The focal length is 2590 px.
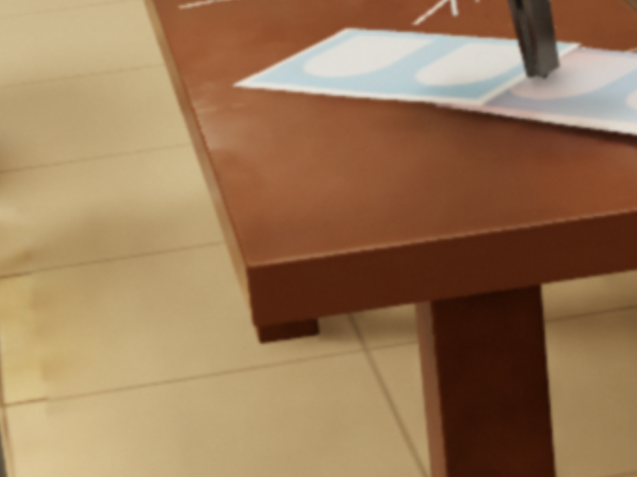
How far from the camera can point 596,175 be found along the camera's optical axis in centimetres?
165.4

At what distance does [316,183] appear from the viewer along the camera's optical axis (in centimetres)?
169.4

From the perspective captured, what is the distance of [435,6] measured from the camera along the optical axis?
6.721 ft

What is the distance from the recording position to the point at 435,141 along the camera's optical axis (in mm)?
1748

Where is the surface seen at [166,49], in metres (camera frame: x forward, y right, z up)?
(2.067, -0.121, 0.150)

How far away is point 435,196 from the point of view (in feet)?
5.41

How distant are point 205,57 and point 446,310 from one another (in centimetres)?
31.1

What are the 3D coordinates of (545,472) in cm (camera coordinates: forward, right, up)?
(186.8, 16.4, -16.9)

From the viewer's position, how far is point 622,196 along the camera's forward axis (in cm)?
161.4

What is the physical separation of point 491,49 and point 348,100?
0.13 metres

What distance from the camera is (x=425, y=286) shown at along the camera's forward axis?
1.59 metres

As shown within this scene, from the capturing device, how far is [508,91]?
181.9 cm

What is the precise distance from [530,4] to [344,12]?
0.29m

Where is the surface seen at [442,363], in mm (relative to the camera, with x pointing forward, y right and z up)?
(1827, 87, -88)

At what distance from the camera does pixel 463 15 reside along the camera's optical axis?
2022 millimetres
